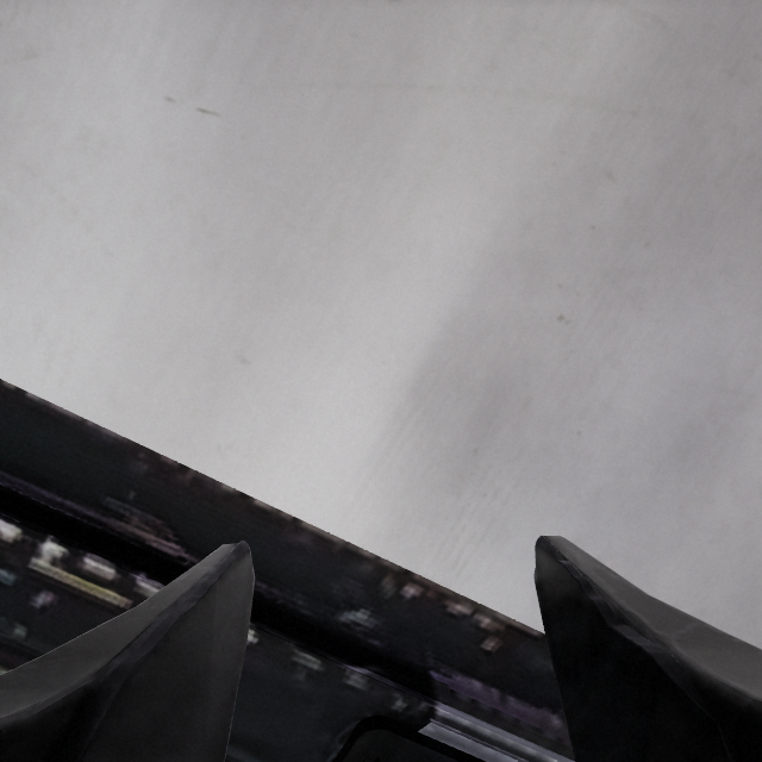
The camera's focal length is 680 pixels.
- Along the approach direction, how far must the gripper still advance to reach point (400, 720)?
- In the pointing direction, the distance still to close between the jaws and point (400, 720) is 0.8 inches.
- Project the fingertip-to-point (239, 410) vector onto the approach axis: how long is it?
- In the gripper's forward direction, the gap from the tips to point (239, 410) measures 3.1 inches.
- What is the depth value of point (70, 478)?
- Relative to the camera, point (70, 478) sits at a depth of 9.7 inches.
- Must the jaws be moved left so they line up with point (70, 478)?
- yes
- State the lateral offset of point (239, 410) with respect to the gripper tips.
- The TCP must translate sideways to align with point (239, 410), by 1.9 inches to the left.
